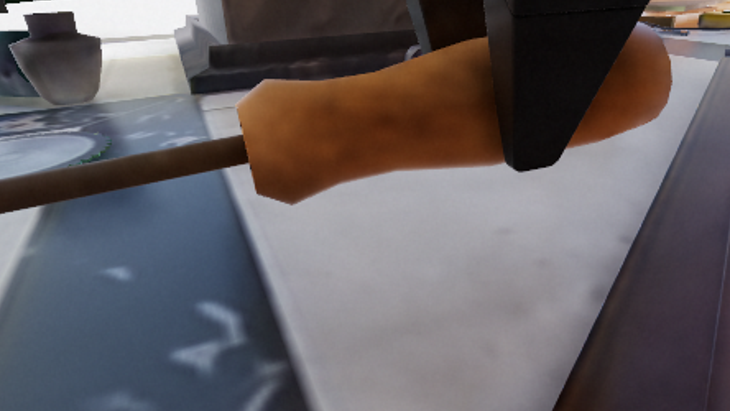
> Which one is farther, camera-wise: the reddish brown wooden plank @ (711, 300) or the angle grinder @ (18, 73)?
the angle grinder
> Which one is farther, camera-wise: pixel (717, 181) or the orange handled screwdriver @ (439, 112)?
pixel (717, 181)
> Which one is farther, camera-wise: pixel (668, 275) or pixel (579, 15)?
pixel (668, 275)
